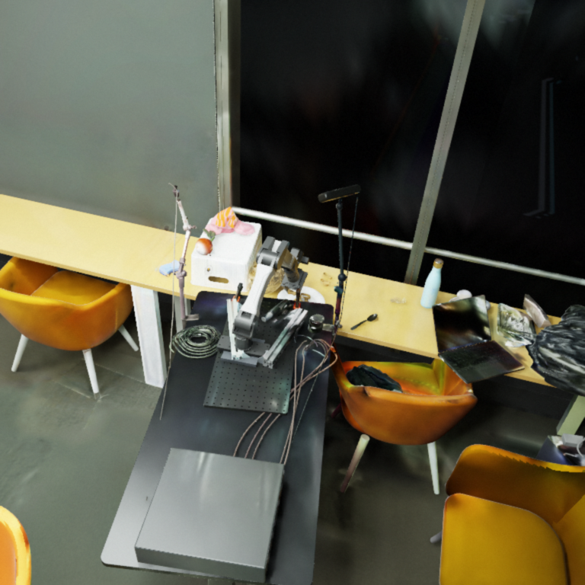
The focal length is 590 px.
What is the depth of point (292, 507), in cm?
179.9
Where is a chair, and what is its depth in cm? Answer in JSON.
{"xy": [94, 308], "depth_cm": 282.6}
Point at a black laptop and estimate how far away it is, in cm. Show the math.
Location: (490, 359)
Endpoints: (465, 298), (485, 379)
Span in the image = sqrt((485 - 465)^2 + (379 - 298)^2) = 83 px
Real span ≈ 38.0 cm
Depth = focal length * real span / span in the image = 590 * 38.0 / 83 = 270.1 cm
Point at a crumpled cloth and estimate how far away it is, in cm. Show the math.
Location: (224, 225)
Endpoints: (230, 207), (230, 232)
Span in the image = 232 - 207 = 25 px
Real span ≈ 12.8 cm
Depth = focal length * real span / span in the image = 590 * 12.8 / 25 = 302.1 cm
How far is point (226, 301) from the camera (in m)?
2.542
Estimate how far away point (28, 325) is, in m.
2.787
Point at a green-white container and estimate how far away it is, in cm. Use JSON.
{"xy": [512, 330], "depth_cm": 266.1}
